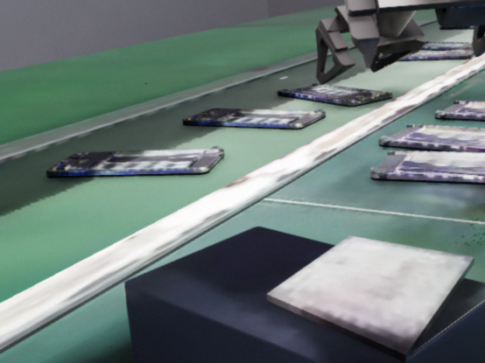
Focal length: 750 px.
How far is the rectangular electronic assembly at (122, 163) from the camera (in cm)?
73.7
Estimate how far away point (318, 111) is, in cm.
90.4
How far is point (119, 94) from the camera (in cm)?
119.8
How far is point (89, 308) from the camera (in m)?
0.427
